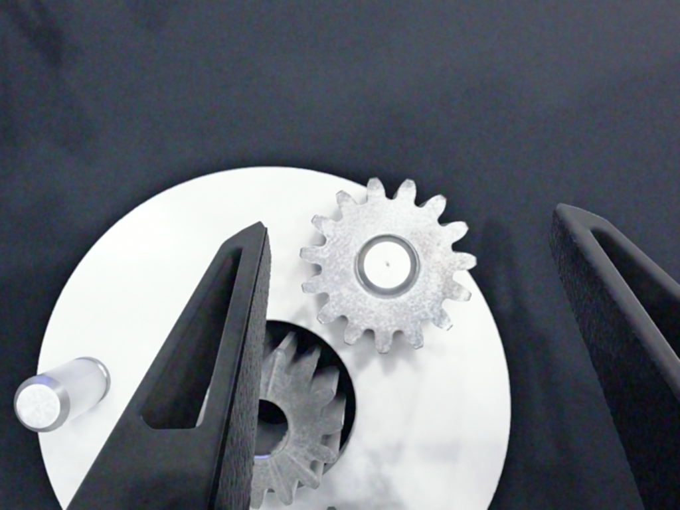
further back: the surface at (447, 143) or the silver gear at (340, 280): surface at (447, 143)
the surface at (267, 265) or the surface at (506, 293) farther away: surface at (506, 293)
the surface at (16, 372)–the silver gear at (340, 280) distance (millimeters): 110
